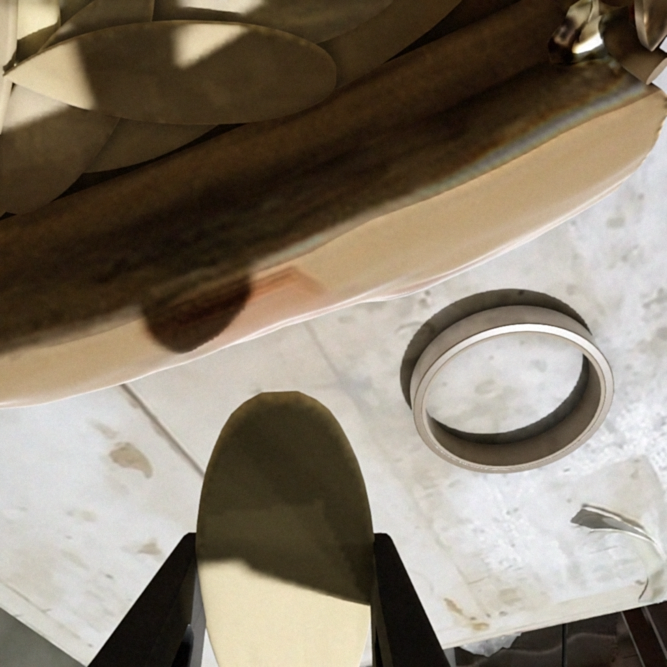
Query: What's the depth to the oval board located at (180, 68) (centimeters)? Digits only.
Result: 18.8
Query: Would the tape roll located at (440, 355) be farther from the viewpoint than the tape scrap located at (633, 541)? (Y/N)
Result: N.
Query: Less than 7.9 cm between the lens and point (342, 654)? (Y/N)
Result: N.
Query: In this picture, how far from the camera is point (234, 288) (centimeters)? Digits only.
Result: 15.4
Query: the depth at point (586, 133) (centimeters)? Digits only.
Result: 13.0
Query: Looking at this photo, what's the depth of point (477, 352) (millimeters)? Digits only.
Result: 284
